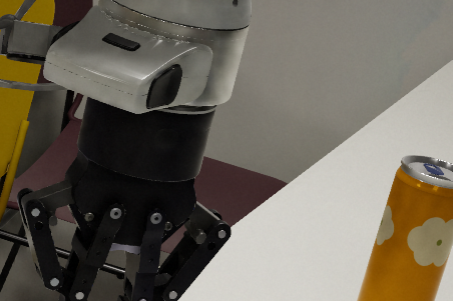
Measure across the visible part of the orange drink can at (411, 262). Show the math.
True span ≈ 5.7 cm
Edge pixels: (371, 250), (443, 272)
Apparent span = √((443 - 371)² + (272 - 250)²) = 75 px
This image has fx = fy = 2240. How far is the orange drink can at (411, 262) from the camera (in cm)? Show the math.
Distance = focal length · true span / apparent span = 2240 · 5.7 / 75 = 170.2 cm
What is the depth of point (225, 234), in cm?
135.1
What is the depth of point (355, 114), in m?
3.207
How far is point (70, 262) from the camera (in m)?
1.356
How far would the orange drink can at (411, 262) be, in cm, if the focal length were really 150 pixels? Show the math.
Distance = focal length · true span / apparent span = 150 · 5.7 / 75 = 11.4 cm
